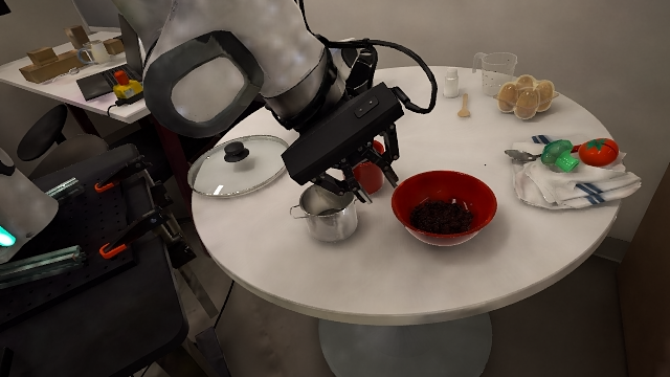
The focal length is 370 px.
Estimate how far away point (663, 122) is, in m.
1.040
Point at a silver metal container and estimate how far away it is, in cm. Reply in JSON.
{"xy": [337, 222], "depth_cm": 60.1}
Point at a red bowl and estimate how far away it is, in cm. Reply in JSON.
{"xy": [423, 183], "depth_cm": 65.1}
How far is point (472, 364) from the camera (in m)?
1.140
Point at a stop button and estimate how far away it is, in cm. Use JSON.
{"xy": [135, 91], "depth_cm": 133.8}
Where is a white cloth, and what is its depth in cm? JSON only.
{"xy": [595, 182], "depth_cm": 62.6}
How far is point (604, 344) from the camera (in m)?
1.148
